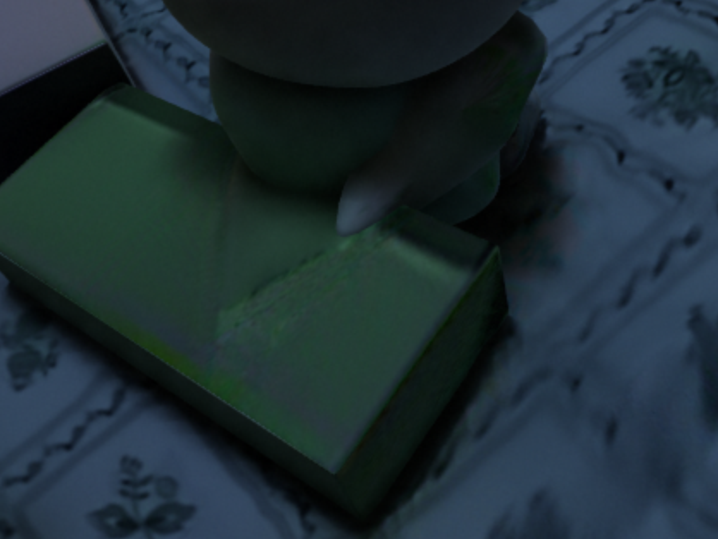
**Question:** I want to know how far the small green carton seen at (342,399) is from the camera. (in centimeters)
**Answer:** 25.3 centimetres.

**Question:** How far apart, point to point, are the surface at (273,466) and the white plush rabbit seen at (418,43), in centimeters?
**Answer:** 14.4 centimetres.

**Question:** How far away from the viewer does the white plush rabbit seen at (418,43) sit, in centimeters?
**Answer:** 25.5 centimetres.

**Question:** Length of the straight line joining the surface at (359,261) and the small green carton seen at (342,399), in centimeters?
**Answer:** 5.0 centimetres.

**Question:** How far is the surface at (303,186) from me, looking through this camera, in centimeters?
**Answer:** 30.1 centimetres.

**Question:** Estimate the distance between the camera and the surface at (359,261). (in centimeters)
**Answer:** 28.1 centimetres.

**Question:** What's the z-distance of the surface at (66,532) from the camera, in centimeters?
**Answer:** 29.1 centimetres.

**Question:** Estimate the distance between the camera and the surface at (273,466). (in centimeters)
**Answer:** 28.7 centimetres.

